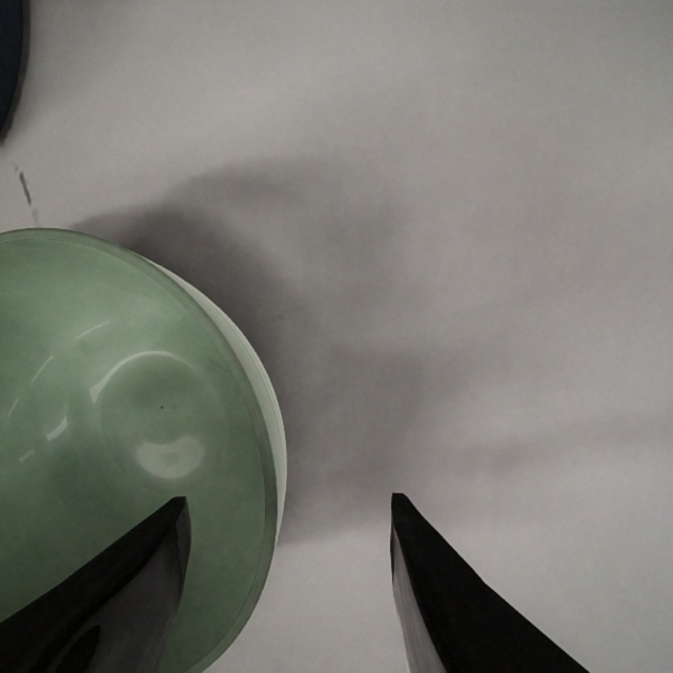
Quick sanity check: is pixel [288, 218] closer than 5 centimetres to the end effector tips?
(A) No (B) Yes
(A) No
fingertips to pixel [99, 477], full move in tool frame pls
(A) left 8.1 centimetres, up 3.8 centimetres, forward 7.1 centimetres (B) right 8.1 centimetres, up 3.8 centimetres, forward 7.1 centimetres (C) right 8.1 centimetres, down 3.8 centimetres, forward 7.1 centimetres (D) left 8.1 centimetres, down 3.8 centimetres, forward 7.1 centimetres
(D) left 8.1 centimetres, down 3.8 centimetres, forward 7.1 centimetres
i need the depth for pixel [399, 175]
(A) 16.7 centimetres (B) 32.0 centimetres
(A) 16.7 centimetres
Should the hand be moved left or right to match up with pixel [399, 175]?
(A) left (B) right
(B) right
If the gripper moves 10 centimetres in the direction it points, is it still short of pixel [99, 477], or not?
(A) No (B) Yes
(A) No
